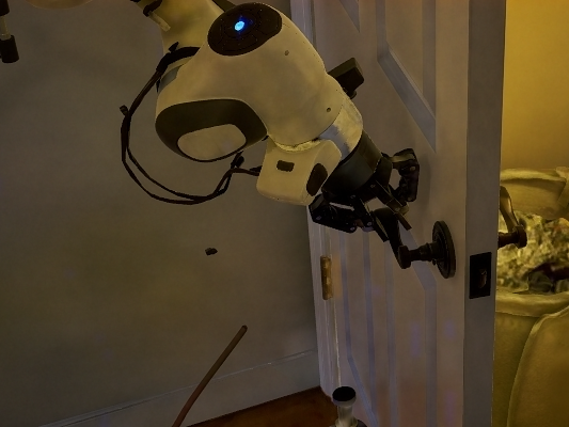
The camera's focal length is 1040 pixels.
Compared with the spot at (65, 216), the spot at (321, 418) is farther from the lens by 1.1 ft.
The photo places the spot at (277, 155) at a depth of 3.5 ft.
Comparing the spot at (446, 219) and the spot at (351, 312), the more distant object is the spot at (351, 312).
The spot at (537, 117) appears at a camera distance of 7.1 ft.
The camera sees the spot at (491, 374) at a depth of 3.9 ft.
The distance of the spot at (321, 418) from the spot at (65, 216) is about 2.4 ft.
